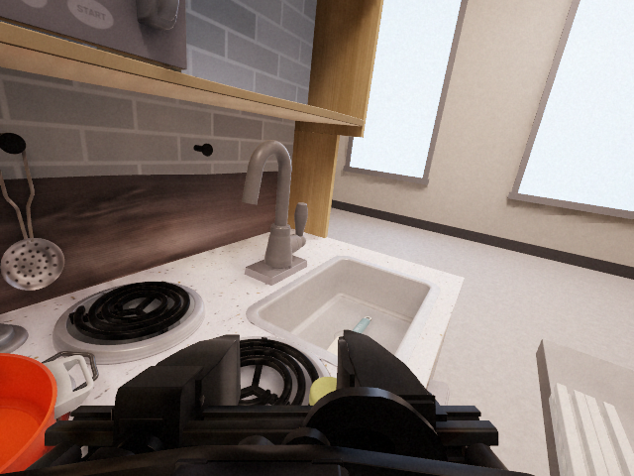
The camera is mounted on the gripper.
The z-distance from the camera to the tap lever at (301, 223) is 47.8 centimeters.
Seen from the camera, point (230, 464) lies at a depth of 4.8 centimeters.
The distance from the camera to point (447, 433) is 6.5 centimeters.
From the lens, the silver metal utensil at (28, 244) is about 29.6 centimeters away.
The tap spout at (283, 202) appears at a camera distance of 42.3 centimeters.
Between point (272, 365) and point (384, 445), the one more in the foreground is point (384, 445).
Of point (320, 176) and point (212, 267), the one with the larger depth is point (320, 176).
